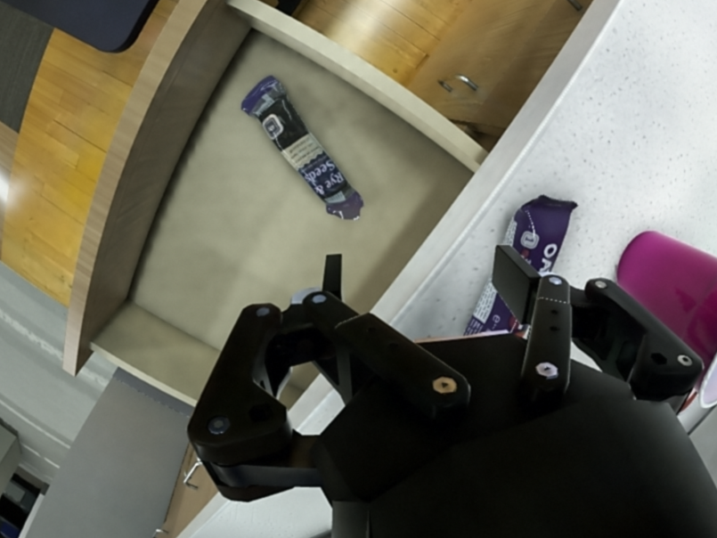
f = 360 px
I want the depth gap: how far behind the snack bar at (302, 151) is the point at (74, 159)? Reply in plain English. In this image, the point at (74, 159) is behind the snack bar at (302, 151) by roughly 597 mm.
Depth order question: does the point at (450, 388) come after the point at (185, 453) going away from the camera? nope
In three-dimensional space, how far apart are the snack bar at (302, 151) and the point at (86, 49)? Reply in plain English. In the real scene, the snack bar at (302, 151) and the point at (86, 49) are separated by 1097 mm, point to point.
